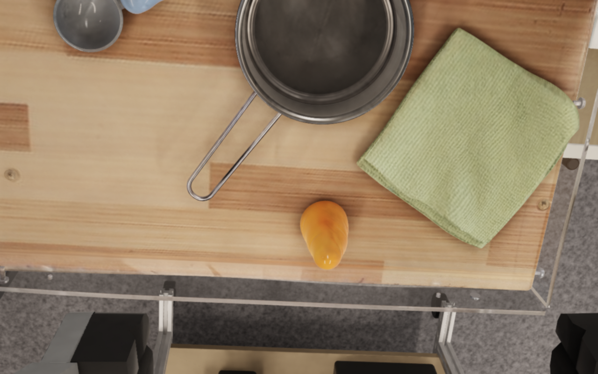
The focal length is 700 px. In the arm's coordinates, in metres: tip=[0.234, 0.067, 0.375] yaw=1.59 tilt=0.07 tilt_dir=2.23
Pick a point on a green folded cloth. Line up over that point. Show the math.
Green folded cloth: at (447, 150)
Going straight down, the gripper lands at: (287, 54)
Gap right in the image ~ 0.097 m
Gap up in the image ~ -0.058 m
Image right, in the arm's axes = (cos(yaw), sin(yaw)) = (cos(1.59), sin(1.59)) = (-0.019, 1.000)
Image up, in the arm's axes = (-sin(yaw), cos(yaw)) = (-1.000, -0.019)
Move = gap right * image right + gap up * image up = 0.097 * (-0.019, 1.000) + (-0.058) * (-1.000, -0.019) = (0.056, 0.098) m
Target = tip + move = (0.234, 0.067) + (0.056, 0.098) = (0.290, 0.165) m
Length of the move = sqrt(0.056**2 + 0.098**2) = 0.113 m
Already lined up (within 0.02 m)? 0.113 >= 0.02, so no
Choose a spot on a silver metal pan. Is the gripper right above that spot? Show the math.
Silver metal pan: at (338, 48)
Going straight down, the gripper lands at: (287, 54)
Gap right in the image ~ 0.030 m
Gap up in the image ~ 0.003 m
Image right, in the arm's axes = (cos(yaw), sin(yaw)) = (cos(1.59), sin(1.59)) = (-0.019, 1.000)
Image up, in the arm's axes = (-sin(yaw), cos(yaw)) = (-1.000, -0.019)
Move = gap right * image right + gap up * image up = 0.030 * (-0.019, 1.000) + 0.003 * (-1.000, -0.019) = (-0.004, 0.030) m
Target = tip + move = (0.234, 0.067) + (-0.004, 0.030) = (0.230, 0.097) m
Length of the move = sqrt((-0.004)**2 + 0.030**2) = 0.030 m
Lined up (within 0.02 m)? 0.030 >= 0.02, so no
